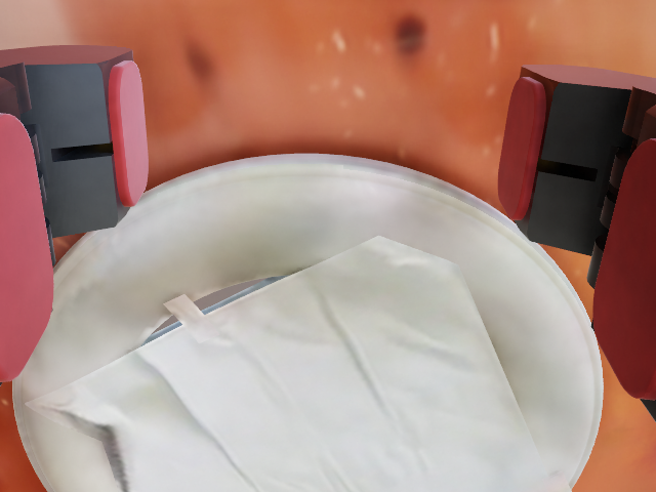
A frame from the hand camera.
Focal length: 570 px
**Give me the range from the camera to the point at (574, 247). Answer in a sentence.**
It's about 5.3 in away.

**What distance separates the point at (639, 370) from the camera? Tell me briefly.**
3.1 in or so.

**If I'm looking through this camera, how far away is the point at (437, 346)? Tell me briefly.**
About 8.5 in.

